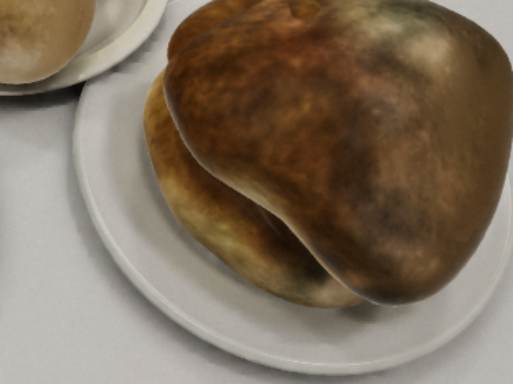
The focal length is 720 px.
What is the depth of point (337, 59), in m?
0.22
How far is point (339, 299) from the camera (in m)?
0.26
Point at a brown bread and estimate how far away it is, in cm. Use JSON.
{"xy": [401, 110], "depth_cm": 21.6}
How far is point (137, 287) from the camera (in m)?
0.26
